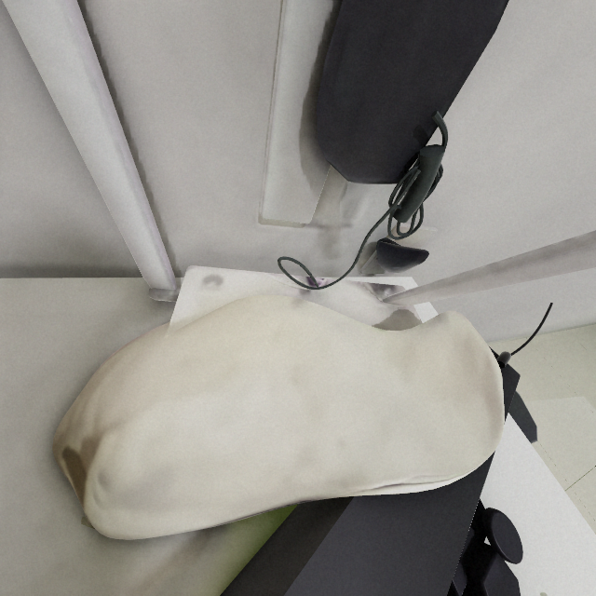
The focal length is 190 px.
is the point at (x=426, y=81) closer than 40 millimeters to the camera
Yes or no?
No.
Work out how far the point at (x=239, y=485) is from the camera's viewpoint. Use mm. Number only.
78
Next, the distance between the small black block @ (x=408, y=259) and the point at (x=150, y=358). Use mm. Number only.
197
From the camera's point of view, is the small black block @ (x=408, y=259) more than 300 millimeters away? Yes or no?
No.
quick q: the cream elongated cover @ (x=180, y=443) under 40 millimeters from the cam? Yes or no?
No.
